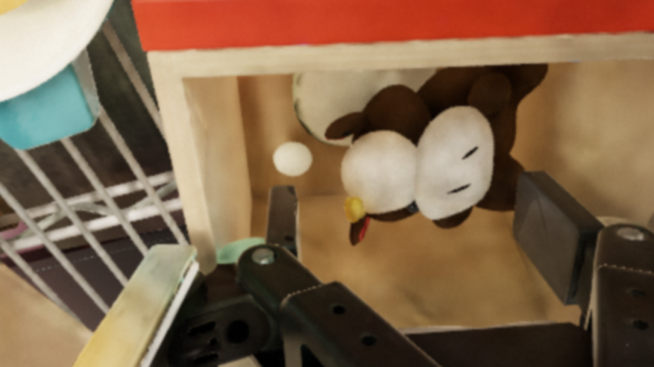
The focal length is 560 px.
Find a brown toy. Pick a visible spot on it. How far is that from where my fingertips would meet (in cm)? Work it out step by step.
Where the fingertips would meet: at (401, 200), depth ≈ 17.1 cm
Brown toy: at (443, 155), depth ≈ 14.8 cm
Forward = object depth - fingertip depth = 14.8 - 17.1 = -2.3 cm
Right of the fingertips ≈ 0.7 cm
Down from the fingertips ≈ -1.1 cm
Distance = sqrt(forward^2 + right^2 + down^2) = sqrt((-2.3)^2 + 0.7^2 + (-1.1)^2) = 2.6 cm
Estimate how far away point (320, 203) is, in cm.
23.4
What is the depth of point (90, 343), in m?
0.089
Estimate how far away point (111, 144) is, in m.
0.646
